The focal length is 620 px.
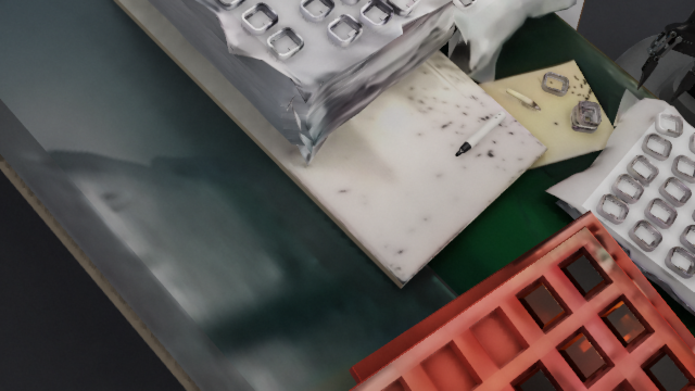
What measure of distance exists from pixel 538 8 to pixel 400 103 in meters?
0.37

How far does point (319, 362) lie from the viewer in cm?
92.3

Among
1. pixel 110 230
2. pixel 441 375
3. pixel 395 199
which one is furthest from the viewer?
pixel 395 199

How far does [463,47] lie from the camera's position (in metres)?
1.16

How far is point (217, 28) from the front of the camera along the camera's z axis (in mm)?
920

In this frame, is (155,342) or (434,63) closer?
(155,342)

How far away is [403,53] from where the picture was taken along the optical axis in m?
1.04

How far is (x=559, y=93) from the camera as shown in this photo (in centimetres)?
118.4

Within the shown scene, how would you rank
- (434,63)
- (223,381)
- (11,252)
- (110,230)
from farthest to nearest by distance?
(11,252)
(434,63)
(110,230)
(223,381)

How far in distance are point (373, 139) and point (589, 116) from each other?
43.0cm

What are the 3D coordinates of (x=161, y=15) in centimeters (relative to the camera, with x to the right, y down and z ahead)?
(-33.4, -32.3, 111.9)

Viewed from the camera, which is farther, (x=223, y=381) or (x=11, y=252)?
(x=11, y=252)

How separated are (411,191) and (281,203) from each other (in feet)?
0.71

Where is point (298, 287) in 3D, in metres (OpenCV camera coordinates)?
(-0.077, 0.142, 0.966)

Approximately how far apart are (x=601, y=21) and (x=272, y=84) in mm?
1809

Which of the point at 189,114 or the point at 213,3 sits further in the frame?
the point at 189,114

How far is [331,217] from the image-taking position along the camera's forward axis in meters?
1.01

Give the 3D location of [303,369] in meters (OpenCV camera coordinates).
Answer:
(-0.065, 0.256, 0.916)

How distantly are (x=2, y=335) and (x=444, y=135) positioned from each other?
4.052 ft

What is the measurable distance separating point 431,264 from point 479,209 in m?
0.13

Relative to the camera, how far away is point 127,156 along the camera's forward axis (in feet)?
3.33

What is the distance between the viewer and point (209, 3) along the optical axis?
0.93 m

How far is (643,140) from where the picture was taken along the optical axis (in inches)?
44.41
